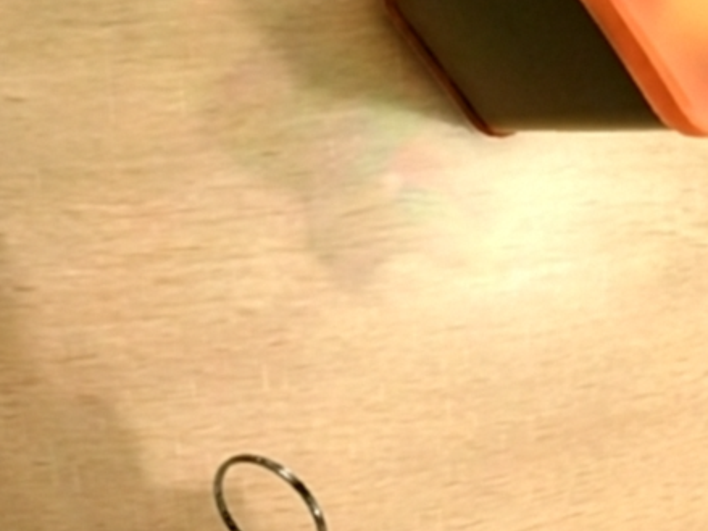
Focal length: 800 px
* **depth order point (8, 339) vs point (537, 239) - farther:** Point (537, 239)
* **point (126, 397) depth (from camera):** 196 mm
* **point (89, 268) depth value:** 189 mm
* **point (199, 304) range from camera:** 197 mm
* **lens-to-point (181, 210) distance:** 192 mm
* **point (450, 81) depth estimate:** 198 mm
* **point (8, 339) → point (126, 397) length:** 33 mm
